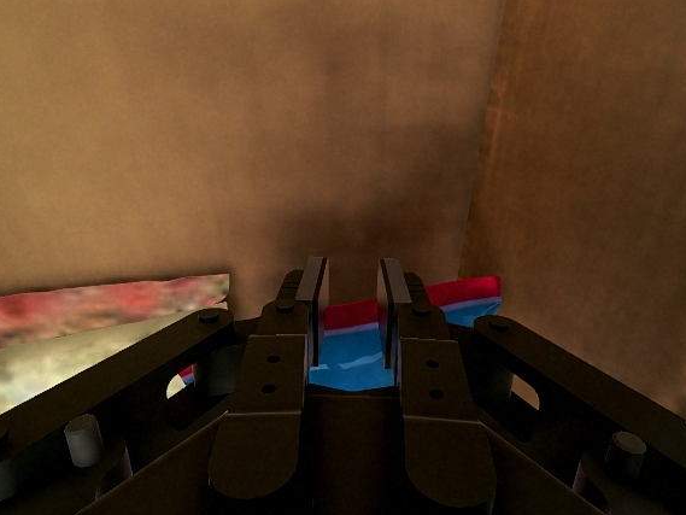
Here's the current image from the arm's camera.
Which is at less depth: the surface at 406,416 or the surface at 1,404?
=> The surface at 406,416.
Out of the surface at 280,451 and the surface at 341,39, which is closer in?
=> The surface at 280,451.
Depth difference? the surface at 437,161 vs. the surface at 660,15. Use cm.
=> 7.3 centimetres.
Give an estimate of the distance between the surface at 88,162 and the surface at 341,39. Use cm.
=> 9.5 centimetres.
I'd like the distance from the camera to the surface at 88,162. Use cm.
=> 14.5 centimetres.
